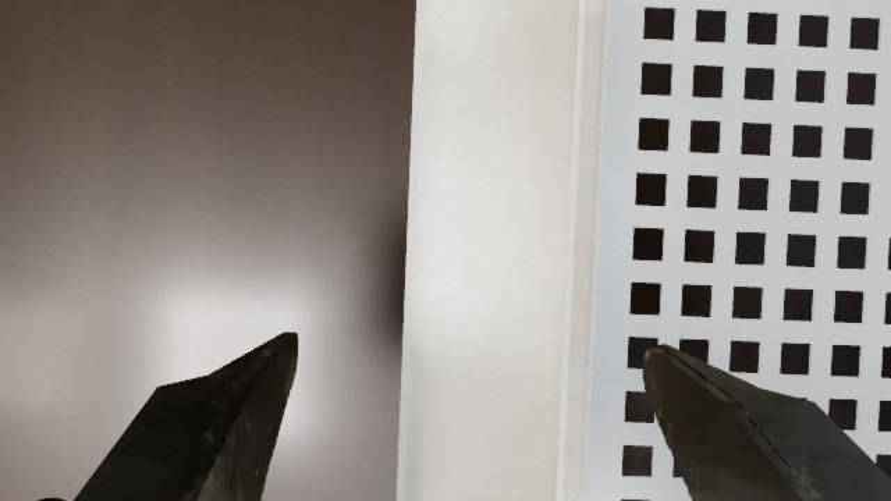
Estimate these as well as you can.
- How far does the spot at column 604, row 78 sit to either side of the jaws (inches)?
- right by 1.0 inches
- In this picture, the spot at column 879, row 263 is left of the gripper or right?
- right
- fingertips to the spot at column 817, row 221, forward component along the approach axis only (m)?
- 0.016 metres
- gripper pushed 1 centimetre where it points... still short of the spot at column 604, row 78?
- yes
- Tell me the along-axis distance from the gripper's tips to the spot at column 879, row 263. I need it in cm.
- 1.4 centimetres
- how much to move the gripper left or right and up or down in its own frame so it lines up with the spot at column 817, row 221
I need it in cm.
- right by 6.8 centimetres; up by 2.0 centimetres
